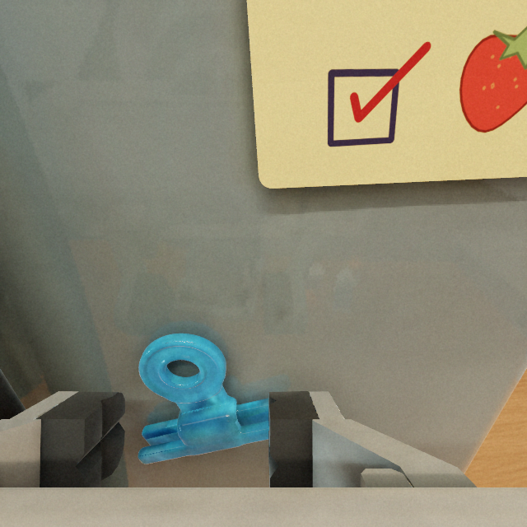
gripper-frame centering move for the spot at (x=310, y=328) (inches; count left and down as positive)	[-1.2, -0.9]
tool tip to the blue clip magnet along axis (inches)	0.5
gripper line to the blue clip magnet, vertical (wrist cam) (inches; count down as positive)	0.3
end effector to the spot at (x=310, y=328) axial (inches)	0.2
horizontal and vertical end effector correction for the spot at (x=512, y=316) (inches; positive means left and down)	[-3.4, -1.0]
